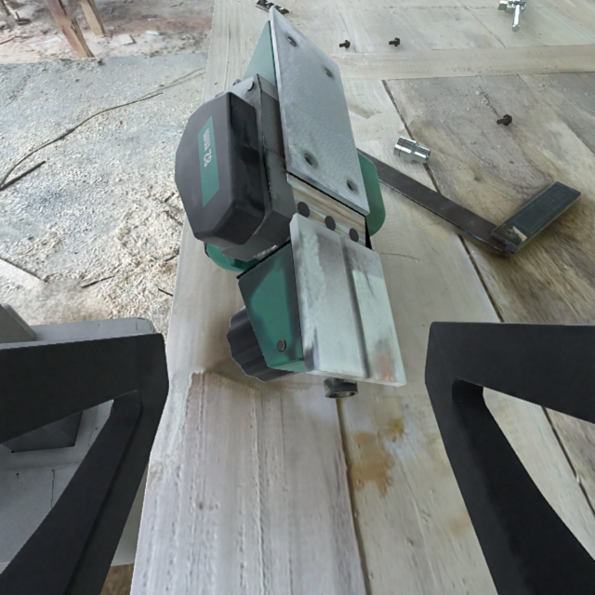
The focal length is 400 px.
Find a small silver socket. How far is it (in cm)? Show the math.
Pixel: (404, 144)
Endpoints: (395, 144), (429, 157)
Span in pixels = √((429 − 395)² + (157 − 144)²) = 36 px
Actual span ≈ 4.2 cm
Distance = focal length × actual span ÷ span in pixels = 400 × 4.2 ÷ 36 = 46.7 cm
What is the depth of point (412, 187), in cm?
42.9
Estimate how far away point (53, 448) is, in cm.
78.9
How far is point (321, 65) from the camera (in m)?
0.316
